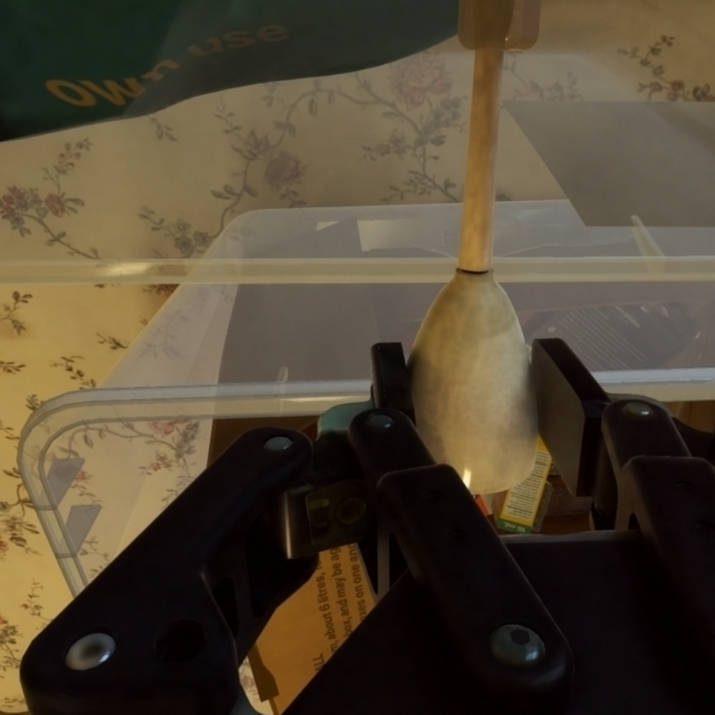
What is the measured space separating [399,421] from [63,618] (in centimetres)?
6.2

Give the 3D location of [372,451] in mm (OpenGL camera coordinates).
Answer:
(3, -16, -117)

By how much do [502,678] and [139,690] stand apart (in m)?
0.039

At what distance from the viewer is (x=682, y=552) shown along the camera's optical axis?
8.6 cm

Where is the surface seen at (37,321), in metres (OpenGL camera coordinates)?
(-0.245, 0.027, -0.535)

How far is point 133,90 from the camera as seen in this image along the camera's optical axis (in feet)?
0.889

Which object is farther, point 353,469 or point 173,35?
point 173,35

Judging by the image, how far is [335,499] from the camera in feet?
0.398

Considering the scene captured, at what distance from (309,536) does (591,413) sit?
2.32 inches

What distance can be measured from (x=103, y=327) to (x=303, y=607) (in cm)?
28.6

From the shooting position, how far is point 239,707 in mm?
83

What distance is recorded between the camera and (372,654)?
8.2cm

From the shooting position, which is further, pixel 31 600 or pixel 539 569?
pixel 31 600

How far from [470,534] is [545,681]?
0.023m

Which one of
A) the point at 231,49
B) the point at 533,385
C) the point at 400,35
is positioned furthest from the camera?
the point at 400,35

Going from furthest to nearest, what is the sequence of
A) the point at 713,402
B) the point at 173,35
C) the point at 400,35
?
the point at 713,402, the point at 400,35, the point at 173,35

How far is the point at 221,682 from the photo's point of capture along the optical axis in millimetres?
78

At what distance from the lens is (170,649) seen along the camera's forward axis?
0.083 m

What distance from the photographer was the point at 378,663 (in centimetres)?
8.0

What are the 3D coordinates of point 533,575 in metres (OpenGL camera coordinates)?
(0.023, -0.029, -0.093)

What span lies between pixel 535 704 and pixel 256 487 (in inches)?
2.11

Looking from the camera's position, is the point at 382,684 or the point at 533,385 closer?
the point at 382,684

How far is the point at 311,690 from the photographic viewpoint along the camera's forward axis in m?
0.078
